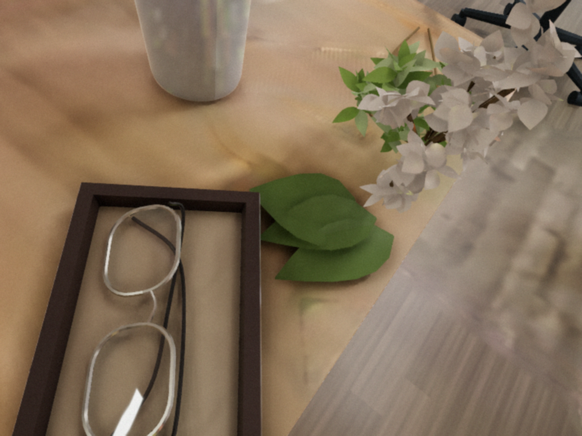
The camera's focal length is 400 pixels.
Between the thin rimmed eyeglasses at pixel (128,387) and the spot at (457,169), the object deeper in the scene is the spot at (457,169).
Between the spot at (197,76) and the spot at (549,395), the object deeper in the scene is the spot at (549,395).
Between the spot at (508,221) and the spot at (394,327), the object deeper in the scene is the spot at (508,221).
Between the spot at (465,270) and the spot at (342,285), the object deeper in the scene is the spot at (465,270).
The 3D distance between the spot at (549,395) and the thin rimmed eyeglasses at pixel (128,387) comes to 116.9 centimetres.
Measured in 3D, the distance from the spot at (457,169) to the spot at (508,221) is 112.9 centimetres.
